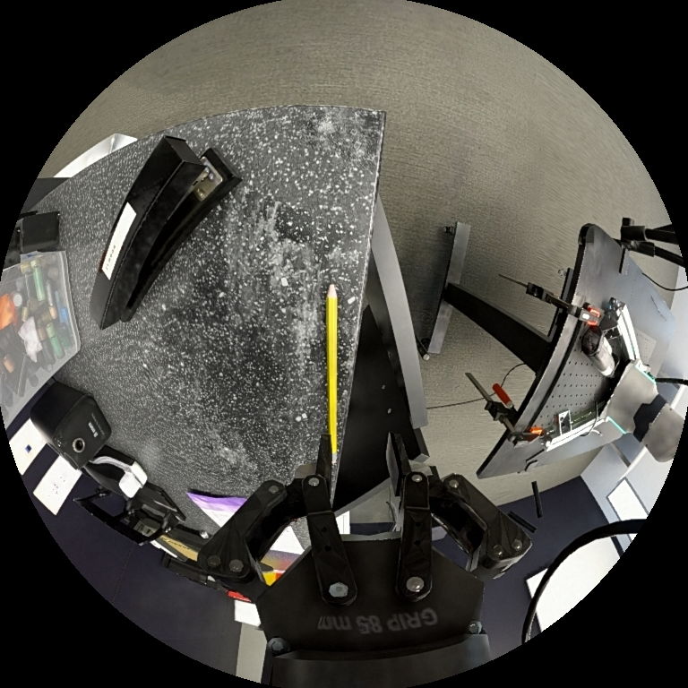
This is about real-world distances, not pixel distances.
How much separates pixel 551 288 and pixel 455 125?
101.1 cm

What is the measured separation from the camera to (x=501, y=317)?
580mm

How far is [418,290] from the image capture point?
1028 mm

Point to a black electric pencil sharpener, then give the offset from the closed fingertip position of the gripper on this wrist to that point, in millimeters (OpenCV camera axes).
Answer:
(90,423), offset (-377, 48, 46)

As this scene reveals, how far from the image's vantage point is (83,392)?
0.208 m

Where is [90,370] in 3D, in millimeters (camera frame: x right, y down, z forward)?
(-344, 36, 194)

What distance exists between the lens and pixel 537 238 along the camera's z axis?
2.907ft

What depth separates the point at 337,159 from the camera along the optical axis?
12.3cm

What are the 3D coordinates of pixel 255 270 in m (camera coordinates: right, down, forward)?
(-0.061, -0.051, 0.155)

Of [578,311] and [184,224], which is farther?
[578,311]

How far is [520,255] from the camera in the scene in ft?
3.066

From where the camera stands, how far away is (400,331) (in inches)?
8.60

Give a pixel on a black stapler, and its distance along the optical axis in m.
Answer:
(160,208), 0.089 m

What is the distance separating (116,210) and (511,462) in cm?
80.4

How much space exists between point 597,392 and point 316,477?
0.687 m

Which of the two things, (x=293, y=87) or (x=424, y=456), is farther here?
(x=293, y=87)

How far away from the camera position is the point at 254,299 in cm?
16.4

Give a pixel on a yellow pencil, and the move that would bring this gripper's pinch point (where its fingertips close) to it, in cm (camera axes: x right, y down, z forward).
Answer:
(331, 395), offset (-2.1, -2.5, 4.3)

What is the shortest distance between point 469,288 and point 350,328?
106.3 cm

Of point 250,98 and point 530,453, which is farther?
point 250,98
